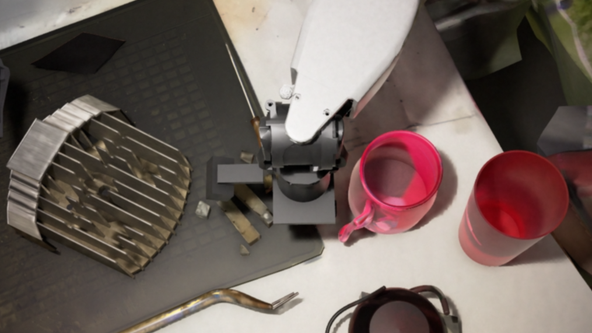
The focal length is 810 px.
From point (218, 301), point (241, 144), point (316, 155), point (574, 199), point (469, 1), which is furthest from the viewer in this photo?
point (469, 1)

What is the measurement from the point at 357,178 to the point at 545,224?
8.29 inches

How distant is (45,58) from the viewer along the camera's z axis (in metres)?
1.030

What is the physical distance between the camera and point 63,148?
959 mm

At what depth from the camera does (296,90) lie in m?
0.710

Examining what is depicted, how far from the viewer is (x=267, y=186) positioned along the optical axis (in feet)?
3.247

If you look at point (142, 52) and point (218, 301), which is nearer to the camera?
point (218, 301)

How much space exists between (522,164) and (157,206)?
41.4 cm

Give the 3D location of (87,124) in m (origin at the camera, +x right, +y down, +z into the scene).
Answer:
(-0.250, -0.051, 0.976)

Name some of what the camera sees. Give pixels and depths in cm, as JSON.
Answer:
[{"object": "pink plastic mug", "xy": [403, 195], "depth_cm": 100.0}, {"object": "red container", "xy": [515, 217], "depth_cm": 97.3}, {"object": "dark maroon rounded container", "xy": [404, 312], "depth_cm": 88.0}, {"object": "long tan block", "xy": [240, 224], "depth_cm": 97.1}, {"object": "bent metal rod", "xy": [170, 313], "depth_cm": 93.9}]

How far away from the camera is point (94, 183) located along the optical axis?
0.976 m

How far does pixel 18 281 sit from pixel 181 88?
1.024 ft

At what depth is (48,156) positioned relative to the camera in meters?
0.928

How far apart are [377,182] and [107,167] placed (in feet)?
1.072

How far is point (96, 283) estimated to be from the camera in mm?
965

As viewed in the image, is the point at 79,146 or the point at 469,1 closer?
the point at 79,146

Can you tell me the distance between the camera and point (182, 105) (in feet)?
3.431

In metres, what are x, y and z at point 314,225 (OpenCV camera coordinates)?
(0.022, 0.072, 0.987)
